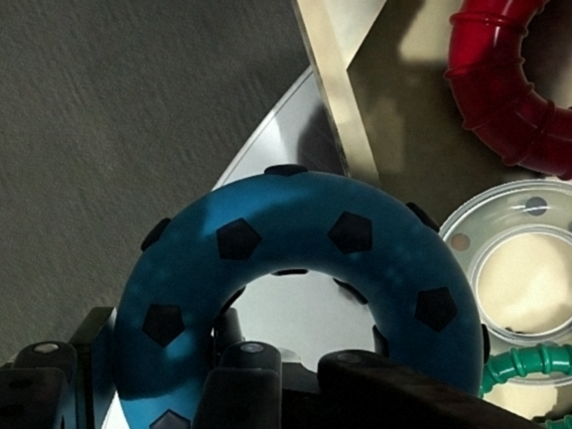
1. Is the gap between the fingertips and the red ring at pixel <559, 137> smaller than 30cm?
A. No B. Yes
B.
